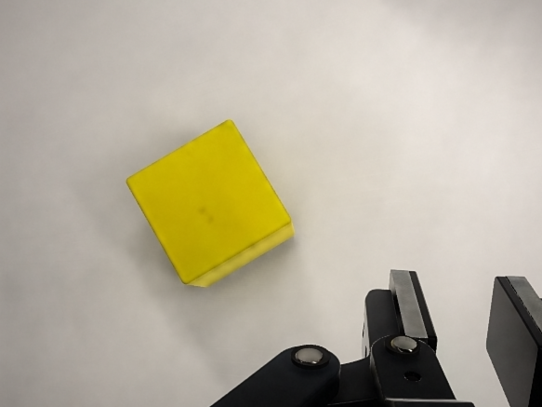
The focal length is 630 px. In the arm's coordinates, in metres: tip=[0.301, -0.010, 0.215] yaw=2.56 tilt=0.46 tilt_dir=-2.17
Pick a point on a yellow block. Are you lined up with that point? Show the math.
Yellow block: pixel (190, 210)
Going straight down, the gripper lands at: (390, 307)
Gap right in the image: about -0.086 m
Gap up in the image: about 0.033 m
Image right, in the arm's axes = (cos(yaw), sin(yaw)) = (cos(2.56), sin(2.56)) = (-0.836, 0.549)
Image up, in the arm's axes = (-sin(yaw), cos(yaw)) = (-0.549, -0.836)
Move = gap right * image right + gap up * image up = -0.086 * (-0.836, 0.549) + 0.033 * (-0.549, -0.836) = (0.054, -0.075) m
Goal = tip + move = (0.301, -0.010) + (0.054, -0.075) = (0.355, -0.085) m
Length of the move = sqrt(0.054^2 + (-0.075)^2) = 0.092 m
Lined up (within 0.02 m)? 0.092 >= 0.02, so no
